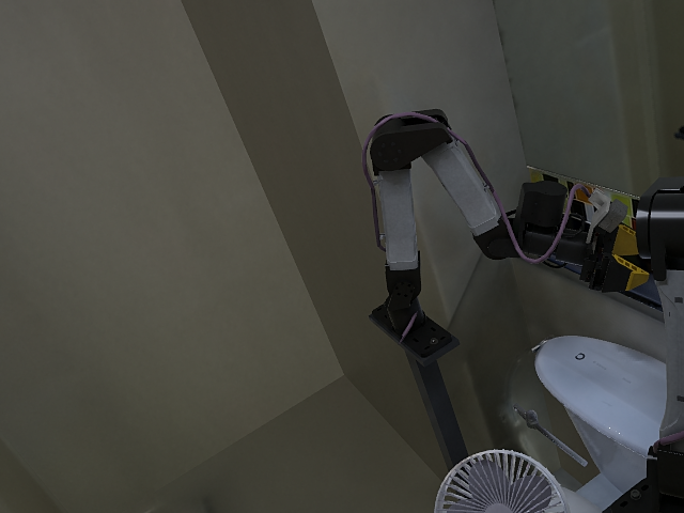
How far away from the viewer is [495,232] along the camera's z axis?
3.478 ft

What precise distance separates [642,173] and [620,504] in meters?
0.601

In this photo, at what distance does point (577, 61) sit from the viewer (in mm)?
1123

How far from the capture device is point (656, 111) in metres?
1.023

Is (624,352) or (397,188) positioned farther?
(624,352)

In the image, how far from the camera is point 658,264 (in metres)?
0.590

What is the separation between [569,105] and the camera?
47.10 inches

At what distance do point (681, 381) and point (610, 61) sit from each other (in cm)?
64.1

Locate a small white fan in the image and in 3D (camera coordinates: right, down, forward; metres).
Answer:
[529,499], at (0.306, 0.394, 1.023)

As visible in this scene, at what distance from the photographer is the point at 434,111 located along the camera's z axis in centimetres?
102.9

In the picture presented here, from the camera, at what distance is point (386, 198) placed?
1.060 meters

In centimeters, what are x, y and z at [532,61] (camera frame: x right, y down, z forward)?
(37.2, -37.9, 122.6)

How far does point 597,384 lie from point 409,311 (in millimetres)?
372

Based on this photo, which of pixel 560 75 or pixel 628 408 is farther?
pixel 560 75

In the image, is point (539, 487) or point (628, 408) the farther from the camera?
point (628, 408)

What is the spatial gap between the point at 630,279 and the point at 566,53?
1.415ft

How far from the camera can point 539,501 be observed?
40.17 inches

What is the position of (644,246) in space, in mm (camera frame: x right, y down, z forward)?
(287, -10, 595)
